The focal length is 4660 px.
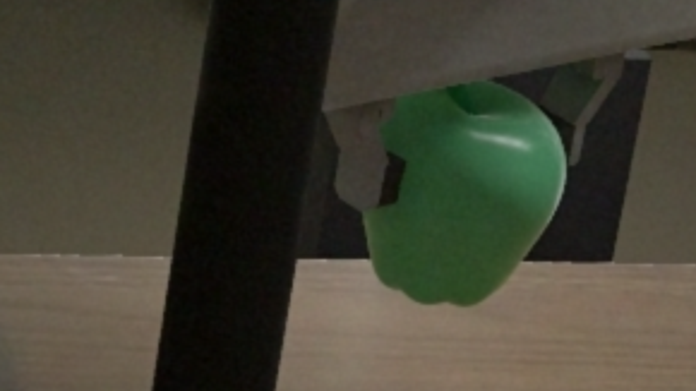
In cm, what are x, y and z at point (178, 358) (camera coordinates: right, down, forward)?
(-3.0, 2.9, 81.7)

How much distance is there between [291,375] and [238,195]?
910 mm

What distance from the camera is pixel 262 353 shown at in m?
0.82

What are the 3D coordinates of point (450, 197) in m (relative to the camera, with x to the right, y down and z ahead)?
(0.034, 0.001, 1.547)

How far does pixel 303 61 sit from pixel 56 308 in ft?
3.10

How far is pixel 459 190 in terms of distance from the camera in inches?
60.85

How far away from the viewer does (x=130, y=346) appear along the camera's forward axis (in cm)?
170.9

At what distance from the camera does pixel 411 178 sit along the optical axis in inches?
61.00

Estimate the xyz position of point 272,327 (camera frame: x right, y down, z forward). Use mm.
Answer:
(-13, 23, 814)

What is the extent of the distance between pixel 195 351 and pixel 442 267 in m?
0.75

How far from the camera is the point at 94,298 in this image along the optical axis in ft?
5.71

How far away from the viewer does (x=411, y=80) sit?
4.984 ft

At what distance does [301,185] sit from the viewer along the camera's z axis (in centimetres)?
80.5

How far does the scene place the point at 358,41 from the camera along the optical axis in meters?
1.50

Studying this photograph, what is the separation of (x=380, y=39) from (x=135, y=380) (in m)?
0.23

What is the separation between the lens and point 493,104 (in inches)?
61.99
